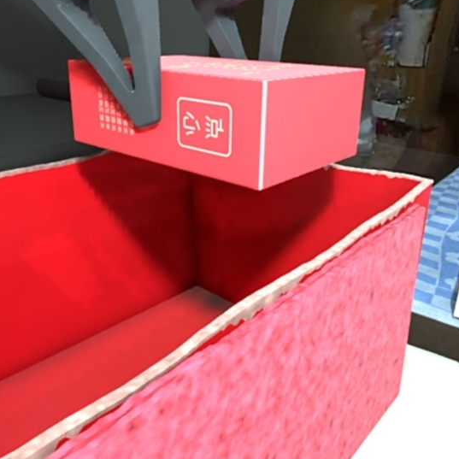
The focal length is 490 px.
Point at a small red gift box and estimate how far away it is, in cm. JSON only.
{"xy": [206, 120], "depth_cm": 19.0}
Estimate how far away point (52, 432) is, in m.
0.100
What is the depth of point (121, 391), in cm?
11.3
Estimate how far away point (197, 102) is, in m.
0.191
